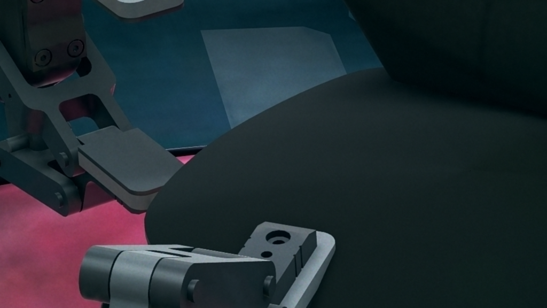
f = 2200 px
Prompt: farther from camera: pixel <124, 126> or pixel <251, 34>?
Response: pixel <251, 34>

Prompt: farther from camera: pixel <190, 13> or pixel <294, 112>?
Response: pixel <190, 13>

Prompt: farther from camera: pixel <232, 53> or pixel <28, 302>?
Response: pixel <232, 53>

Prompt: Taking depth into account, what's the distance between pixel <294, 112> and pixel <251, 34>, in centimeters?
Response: 28

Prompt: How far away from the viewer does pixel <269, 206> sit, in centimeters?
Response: 59

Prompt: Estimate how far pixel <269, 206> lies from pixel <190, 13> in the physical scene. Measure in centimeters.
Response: 36

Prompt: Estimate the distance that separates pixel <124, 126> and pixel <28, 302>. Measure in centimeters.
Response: 9

